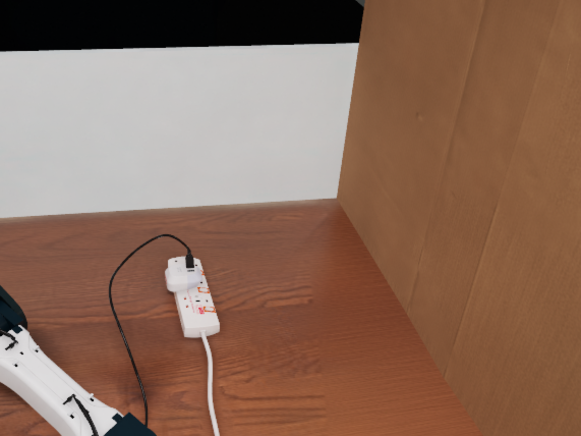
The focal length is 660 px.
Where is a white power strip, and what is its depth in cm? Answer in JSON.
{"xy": [195, 322], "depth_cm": 119.1}
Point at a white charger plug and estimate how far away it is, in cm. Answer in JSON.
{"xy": [175, 277], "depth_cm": 124.2}
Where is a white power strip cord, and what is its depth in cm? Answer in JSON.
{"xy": [214, 420], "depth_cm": 103.7}
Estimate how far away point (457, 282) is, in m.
1.077
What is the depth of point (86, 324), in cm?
120.9
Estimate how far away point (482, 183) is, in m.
0.981
